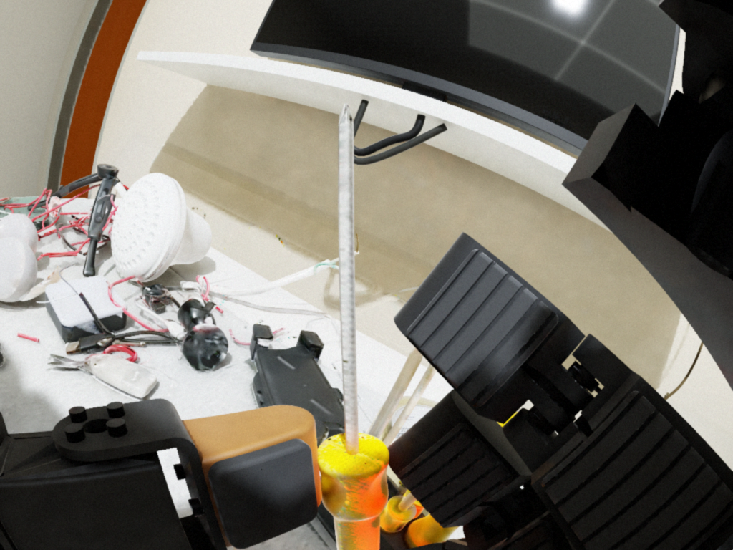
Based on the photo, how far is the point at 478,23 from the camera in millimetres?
394

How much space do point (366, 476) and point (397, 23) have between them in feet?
1.911

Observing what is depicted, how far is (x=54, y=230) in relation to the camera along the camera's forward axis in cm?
31.5

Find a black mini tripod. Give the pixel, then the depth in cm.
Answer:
(103, 213), 33.2 cm

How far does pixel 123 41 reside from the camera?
107.4 cm

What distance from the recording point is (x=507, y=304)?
2.10 inches

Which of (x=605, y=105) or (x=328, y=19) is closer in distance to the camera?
(x=605, y=105)

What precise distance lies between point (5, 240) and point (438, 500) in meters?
0.375

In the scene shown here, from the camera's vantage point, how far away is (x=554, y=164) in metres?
0.302

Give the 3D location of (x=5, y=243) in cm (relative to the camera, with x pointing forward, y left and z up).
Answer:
(17.7, 32.7, 2.8)

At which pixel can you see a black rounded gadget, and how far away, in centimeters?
[209,340], 26.5 centimeters

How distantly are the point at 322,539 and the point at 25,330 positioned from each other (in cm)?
30.0

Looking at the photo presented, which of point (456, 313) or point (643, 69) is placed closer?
point (456, 313)

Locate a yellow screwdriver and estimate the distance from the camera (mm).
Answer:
(345, 455), 69 mm

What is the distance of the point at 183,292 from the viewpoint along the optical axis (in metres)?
0.369

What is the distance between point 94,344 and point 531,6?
690 mm

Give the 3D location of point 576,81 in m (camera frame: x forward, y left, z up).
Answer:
(0.364, -0.303, 0.278)

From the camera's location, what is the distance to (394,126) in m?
0.516

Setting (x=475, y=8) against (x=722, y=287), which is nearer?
(x=722, y=287)

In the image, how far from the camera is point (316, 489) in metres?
0.066
